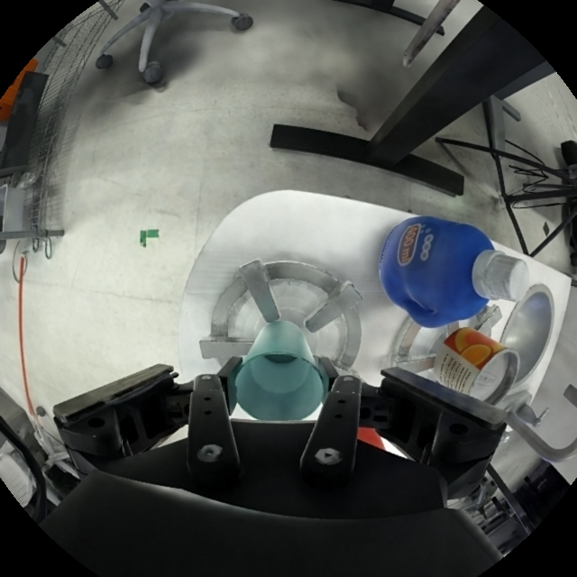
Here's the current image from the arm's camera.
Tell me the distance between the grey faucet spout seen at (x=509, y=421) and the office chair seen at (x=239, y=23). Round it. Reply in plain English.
The distance is about 123 centimetres.
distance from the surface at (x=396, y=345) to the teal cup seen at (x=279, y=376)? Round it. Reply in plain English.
That's roughly 11 centimetres.
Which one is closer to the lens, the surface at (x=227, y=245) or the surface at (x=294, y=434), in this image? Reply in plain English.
That's the surface at (x=294, y=434).
